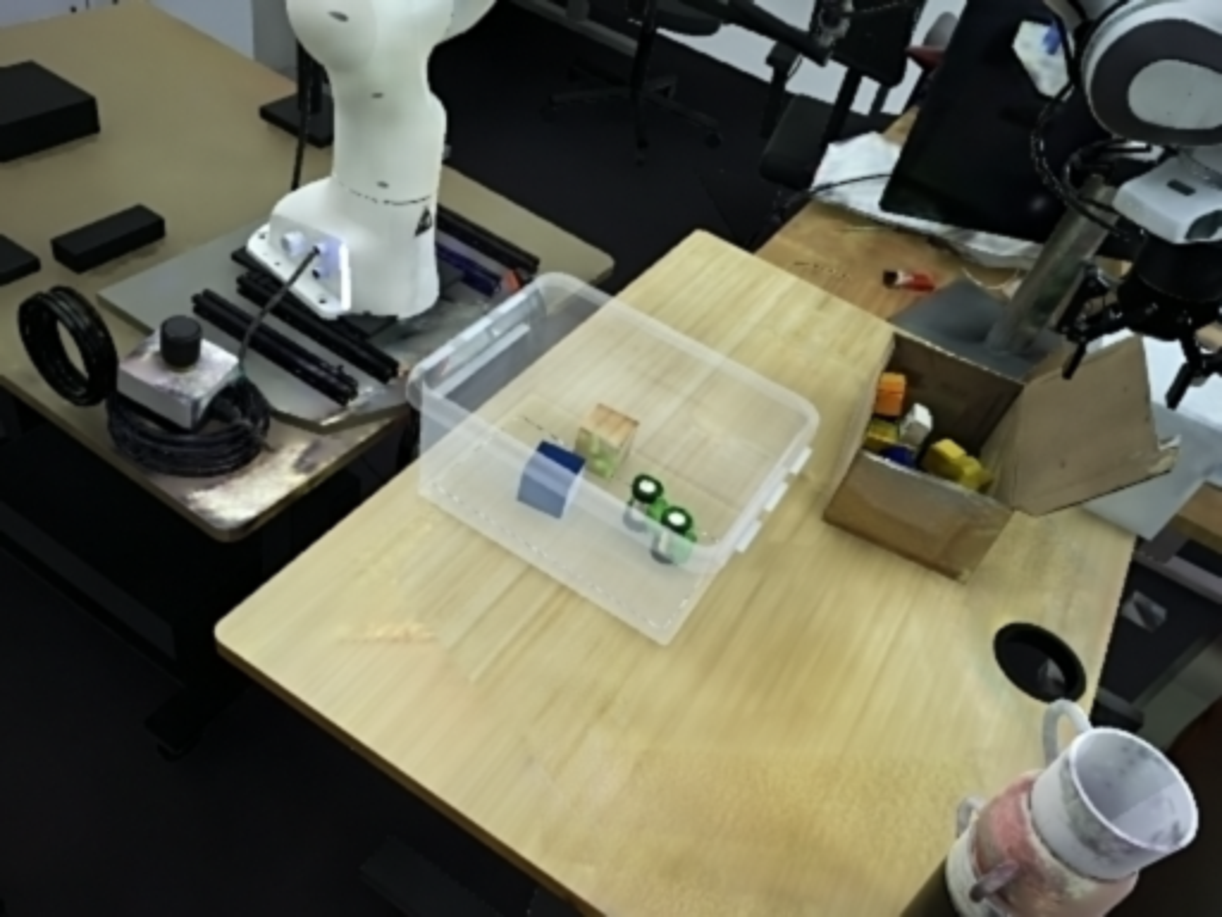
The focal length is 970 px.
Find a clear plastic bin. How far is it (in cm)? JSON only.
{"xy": [652, 373], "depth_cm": 98.7}
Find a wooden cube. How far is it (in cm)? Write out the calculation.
Pixel: (602, 450)
Edges: (589, 471), (618, 413)
Apparent span = √((618 - 589)² + (471 - 413)²) = 65 px
Actual span ≈ 6.6 cm
Distance = focal length × actual span / apparent span = 970 × 6.6 / 65 = 98.5 cm
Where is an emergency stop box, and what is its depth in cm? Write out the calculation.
Pixel: (180, 380)
Edges: (139, 346), (227, 424)
Apparent span = √((227 - 139)² + (424 - 346)²) = 118 px
Actual span ≈ 10.2 cm
Distance = focal length × actual span / apparent span = 970 × 10.2 / 118 = 83.8 cm
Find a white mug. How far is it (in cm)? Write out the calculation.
Pixel: (1106, 774)
Edges: (1070, 866), (1138, 737)
Apparent span = √((1138 - 1070)² + (866 - 737)²) = 146 px
Actual span ≈ 8.3 cm
Distance = focal length × actual span / apparent span = 970 × 8.3 / 146 = 55.1 cm
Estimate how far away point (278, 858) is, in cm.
146.1
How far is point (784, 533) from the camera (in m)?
1.009
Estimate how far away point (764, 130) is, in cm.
264.8
